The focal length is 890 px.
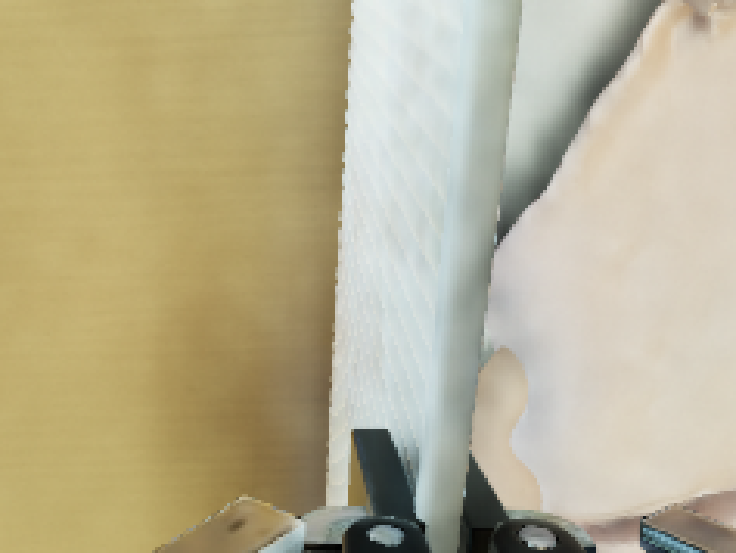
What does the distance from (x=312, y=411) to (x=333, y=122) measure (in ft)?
0.355

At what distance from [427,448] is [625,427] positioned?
0.181 meters

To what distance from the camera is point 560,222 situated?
0.871 ft

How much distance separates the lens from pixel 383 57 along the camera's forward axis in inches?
7.77

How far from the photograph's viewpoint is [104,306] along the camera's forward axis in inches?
12.00

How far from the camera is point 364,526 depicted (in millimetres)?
126

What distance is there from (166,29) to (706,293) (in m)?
0.183

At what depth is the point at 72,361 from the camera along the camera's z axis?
0.312 m

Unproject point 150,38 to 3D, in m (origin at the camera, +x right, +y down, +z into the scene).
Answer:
(-0.068, -0.075, 0.271)

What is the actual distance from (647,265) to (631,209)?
20 millimetres

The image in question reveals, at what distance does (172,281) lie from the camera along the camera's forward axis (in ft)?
0.998

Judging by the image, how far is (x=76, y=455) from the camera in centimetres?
32.7

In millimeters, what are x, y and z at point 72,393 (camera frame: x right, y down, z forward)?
(-108, 43, 317)

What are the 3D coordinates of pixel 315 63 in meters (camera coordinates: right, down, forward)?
(-0.017, -0.068, 0.280)

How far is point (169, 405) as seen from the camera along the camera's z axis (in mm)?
323

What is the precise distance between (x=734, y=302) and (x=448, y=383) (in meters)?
0.187

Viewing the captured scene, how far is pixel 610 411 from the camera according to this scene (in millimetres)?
291
